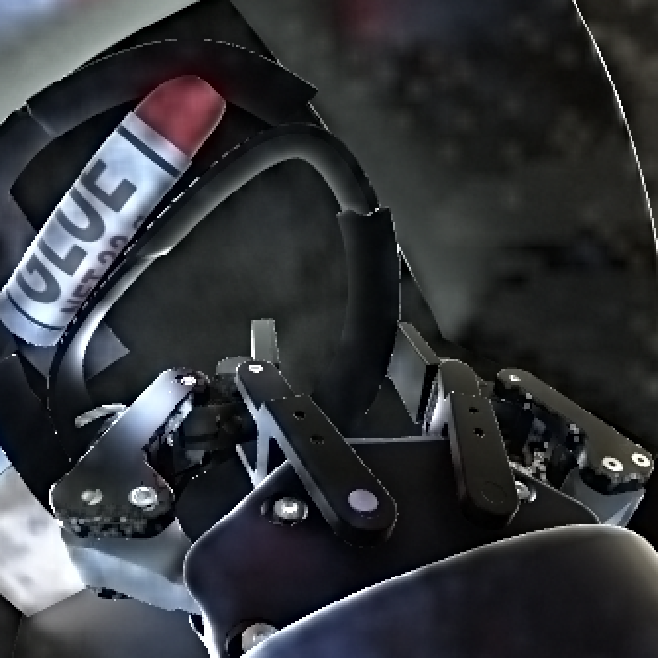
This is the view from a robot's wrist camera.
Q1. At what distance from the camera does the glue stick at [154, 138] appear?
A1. 13.9 centimeters

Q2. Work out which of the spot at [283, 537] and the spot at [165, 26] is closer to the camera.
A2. The spot at [283, 537]

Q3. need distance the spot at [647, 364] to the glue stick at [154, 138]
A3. 18.9 centimeters

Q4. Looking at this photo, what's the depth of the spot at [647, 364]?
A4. 12.5 centimeters

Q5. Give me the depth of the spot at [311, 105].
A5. 18.5 centimeters

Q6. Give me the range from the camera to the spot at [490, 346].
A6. 21.3 centimeters

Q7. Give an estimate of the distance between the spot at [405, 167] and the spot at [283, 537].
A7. 14.6 centimeters

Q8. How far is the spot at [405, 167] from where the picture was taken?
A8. 17.0 centimeters

